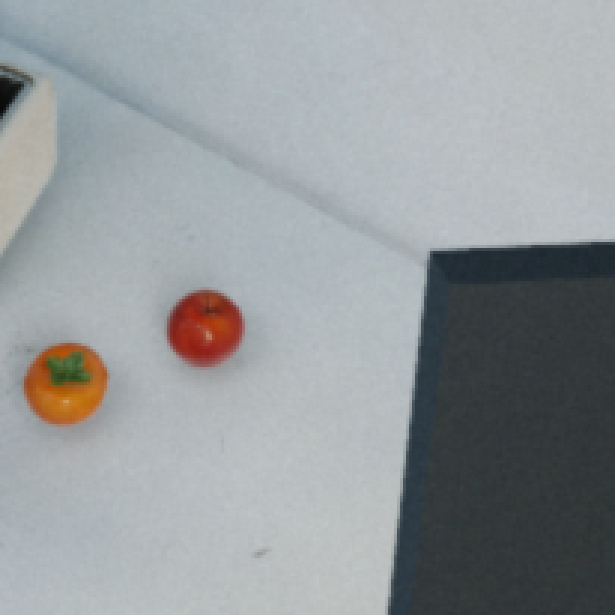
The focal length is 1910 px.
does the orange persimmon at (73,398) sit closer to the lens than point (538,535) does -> No.
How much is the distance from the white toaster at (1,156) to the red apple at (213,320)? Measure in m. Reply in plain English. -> 0.3 metres
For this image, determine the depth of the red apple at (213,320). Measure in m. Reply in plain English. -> It's roughly 1.9 metres from the lens.
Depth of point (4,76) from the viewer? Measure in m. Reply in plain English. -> Point (4,76) sits about 2.0 metres away.
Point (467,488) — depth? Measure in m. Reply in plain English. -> Roughly 0.9 metres.
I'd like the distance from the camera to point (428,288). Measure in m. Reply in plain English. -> Estimated at 0.9 metres.
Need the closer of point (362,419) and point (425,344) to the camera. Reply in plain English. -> Point (425,344), I think.
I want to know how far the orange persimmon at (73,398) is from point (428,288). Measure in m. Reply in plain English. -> My estimate is 1.0 metres.
